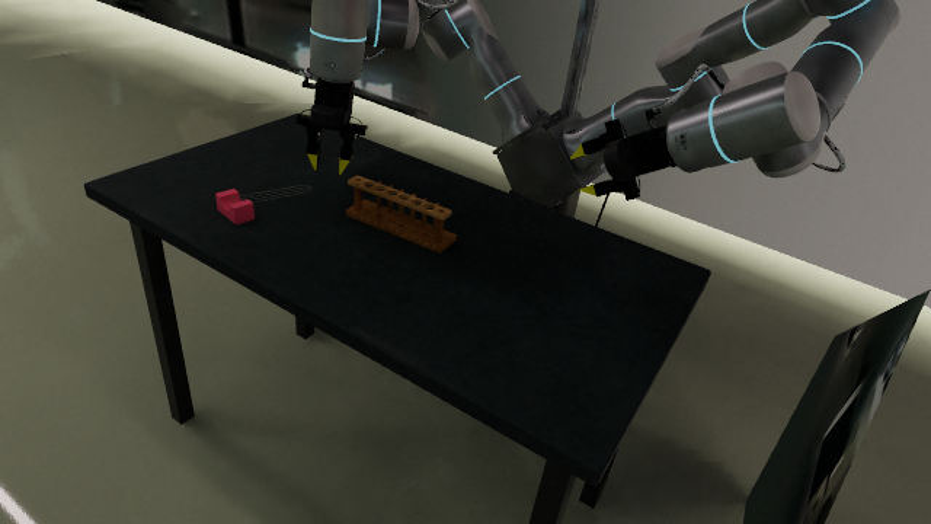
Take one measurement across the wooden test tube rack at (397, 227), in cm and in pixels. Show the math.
True span ~ 23.6 cm
Edge pixels: (354, 194), (456, 235)
Apparent span = sqrt((456 - 354)**2 + (235 - 194)**2) = 110 px
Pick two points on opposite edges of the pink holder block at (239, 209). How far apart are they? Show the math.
True span ~ 9.0 cm
Edge pixels: (217, 193), (252, 219)
Apparent span = sqrt((252 - 217)**2 + (219 - 193)**2) = 44 px
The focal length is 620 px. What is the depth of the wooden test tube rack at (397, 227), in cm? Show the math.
Distance from the camera = focal length * true span / apparent span = 620 * 23.6 / 110 = 133.0 cm
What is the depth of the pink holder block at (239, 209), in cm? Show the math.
Distance from the camera = focal length * true span / apparent span = 620 * 9.0 / 44 = 126.8 cm
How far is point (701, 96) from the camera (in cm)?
147.5
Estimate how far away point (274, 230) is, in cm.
127.7
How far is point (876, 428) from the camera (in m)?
2.06
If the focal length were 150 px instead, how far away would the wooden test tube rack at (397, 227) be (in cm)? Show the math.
Distance from the camera = focal length * true span / apparent span = 150 * 23.6 / 110 = 32.2 cm
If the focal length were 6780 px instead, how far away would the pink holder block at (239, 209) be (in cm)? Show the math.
Distance from the camera = focal length * true span / apparent span = 6780 * 9.0 / 44 = 1386.8 cm
